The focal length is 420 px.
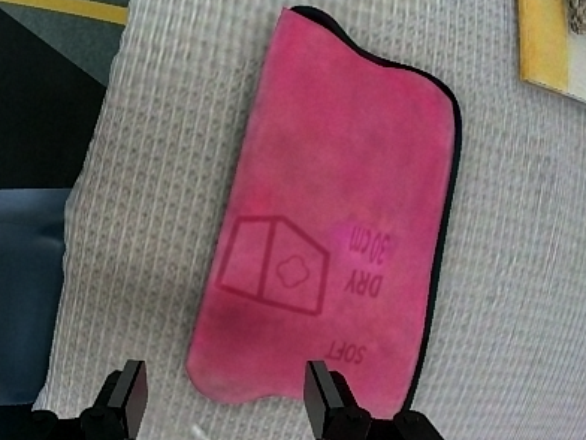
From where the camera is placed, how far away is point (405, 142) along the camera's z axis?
0.251 metres

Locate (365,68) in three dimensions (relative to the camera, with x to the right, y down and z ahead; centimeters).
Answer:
(4.6, -9.1, 24.7)

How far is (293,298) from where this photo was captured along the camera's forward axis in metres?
0.252

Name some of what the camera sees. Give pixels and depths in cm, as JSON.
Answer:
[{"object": "pink cloth", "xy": [328, 210], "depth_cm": 24.8}]

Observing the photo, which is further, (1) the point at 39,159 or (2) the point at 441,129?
(1) the point at 39,159

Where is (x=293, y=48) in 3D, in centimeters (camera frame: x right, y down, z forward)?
(0.2, -9.3, 21.9)

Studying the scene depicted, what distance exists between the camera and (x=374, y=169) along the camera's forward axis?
0.248m

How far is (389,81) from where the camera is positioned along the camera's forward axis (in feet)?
0.829

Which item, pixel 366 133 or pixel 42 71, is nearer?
pixel 366 133

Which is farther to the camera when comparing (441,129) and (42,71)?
(42,71)

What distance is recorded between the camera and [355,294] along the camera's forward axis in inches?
10.23

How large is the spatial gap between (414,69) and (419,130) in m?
0.041

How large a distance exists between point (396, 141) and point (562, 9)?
199mm

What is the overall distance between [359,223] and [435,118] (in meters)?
0.084

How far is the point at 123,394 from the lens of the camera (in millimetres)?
134

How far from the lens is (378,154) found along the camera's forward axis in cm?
24.7

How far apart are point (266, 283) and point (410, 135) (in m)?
0.124

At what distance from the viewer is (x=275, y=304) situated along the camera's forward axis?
25.1 centimetres
